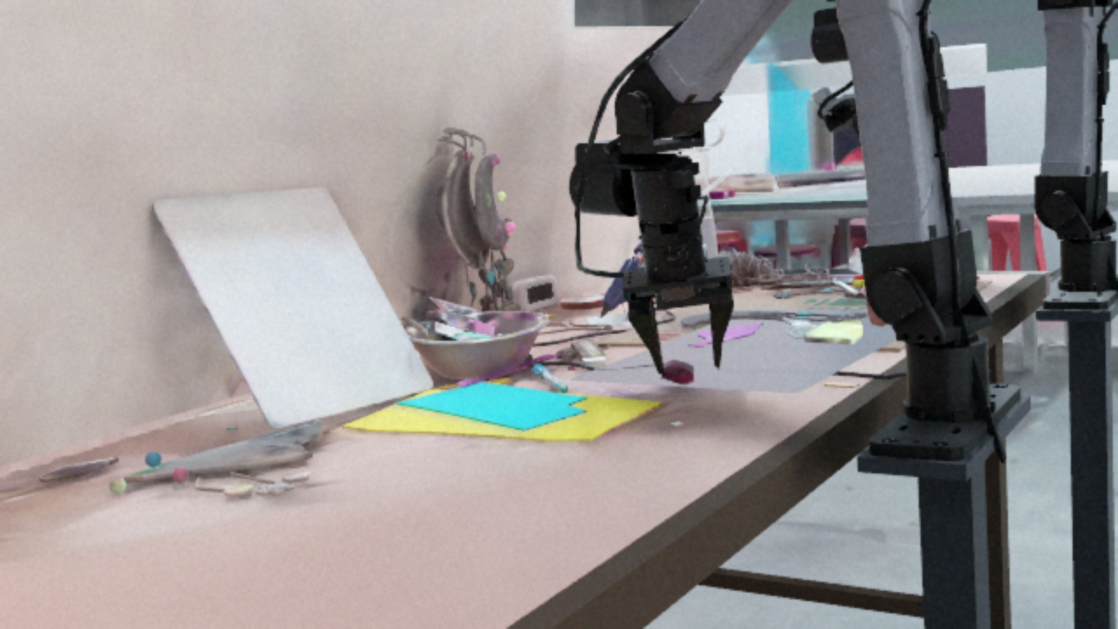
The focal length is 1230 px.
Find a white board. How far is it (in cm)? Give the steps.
Location: (278, 243)
Opposite edges: (237, 194), (354, 410)
Size in the image = √((354 - 237)² + (410 - 194)²) = 246 px
Actual size ≈ 25.9 cm
Depth = focal length · actual size / size in the image = 1230 · 25.9 / 246 = 129.5 cm
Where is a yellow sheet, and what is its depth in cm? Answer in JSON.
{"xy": [607, 409], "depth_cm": 113.7}
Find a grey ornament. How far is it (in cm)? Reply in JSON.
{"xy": [262, 449], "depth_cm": 106.7}
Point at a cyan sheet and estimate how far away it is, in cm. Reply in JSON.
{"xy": [474, 399], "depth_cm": 121.8}
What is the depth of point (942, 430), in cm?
92.7
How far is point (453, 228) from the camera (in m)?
1.47
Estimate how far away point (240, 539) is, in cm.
86.7
